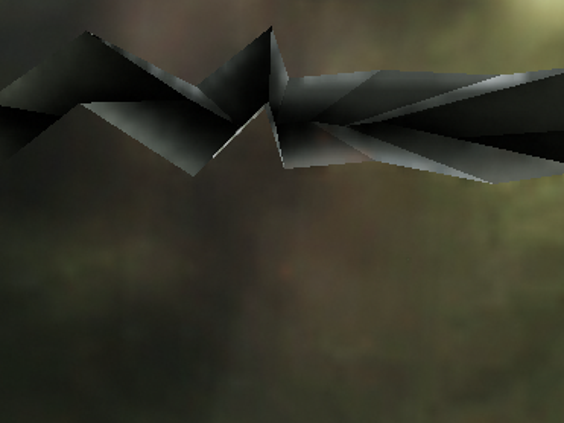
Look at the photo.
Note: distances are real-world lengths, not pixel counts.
The spot at x=303, y=397 and the spot at x=455, y=57 sit about 1.6 centimeters from each other.
The distance between the lens and the spot at x=392, y=343 is 6.9 centimeters.
Along the camera's viewing axis, the spot at x=455, y=57 is 6.7 centimeters out.
The spot at x=303, y=397 has a depth from the camera of 7.0 centimeters.
The photo places the spot at x=139, y=49 at a depth of 6.9 centimeters.
distance from the spot at x=318, y=216 to the spot at x=111, y=194 is roughly 0.9 centimeters
The spot at x=380, y=101 and the spot at x=139, y=49 are 1.0 centimeters apart.
